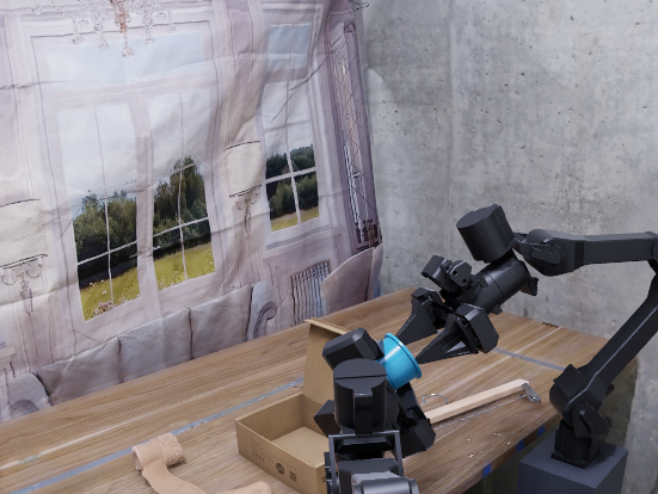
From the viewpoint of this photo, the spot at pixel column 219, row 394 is 1.29 meters away.
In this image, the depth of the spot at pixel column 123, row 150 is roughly 1.21 meters.
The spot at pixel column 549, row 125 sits 1.48 meters from the camera.
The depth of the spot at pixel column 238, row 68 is 1.39 meters.
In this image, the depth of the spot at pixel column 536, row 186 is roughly 1.54 meters.
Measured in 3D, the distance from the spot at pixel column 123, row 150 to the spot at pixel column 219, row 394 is 0.52 meters.
